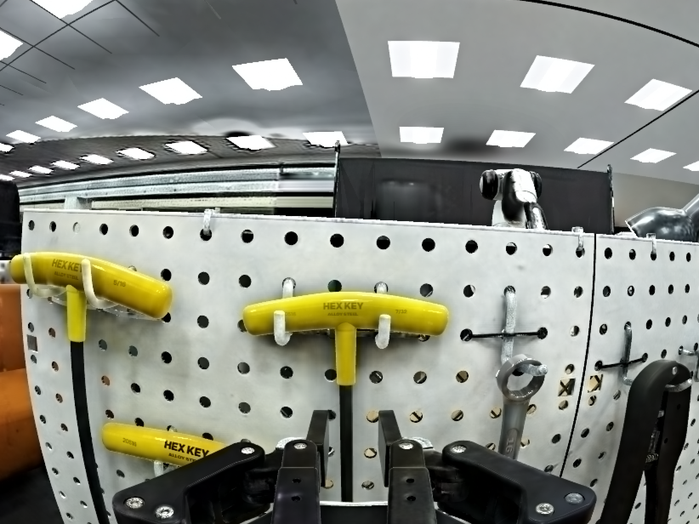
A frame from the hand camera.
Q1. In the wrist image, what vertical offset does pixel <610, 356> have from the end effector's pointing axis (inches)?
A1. 0.6 inches up

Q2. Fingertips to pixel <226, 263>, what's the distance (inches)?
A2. 4.4 inches

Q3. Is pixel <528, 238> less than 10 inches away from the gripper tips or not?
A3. yes

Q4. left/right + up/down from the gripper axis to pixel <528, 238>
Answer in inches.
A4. 4.1 inches to the right; 3.7 inches up

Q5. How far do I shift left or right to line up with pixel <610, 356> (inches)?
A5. 6.9 inches to the right

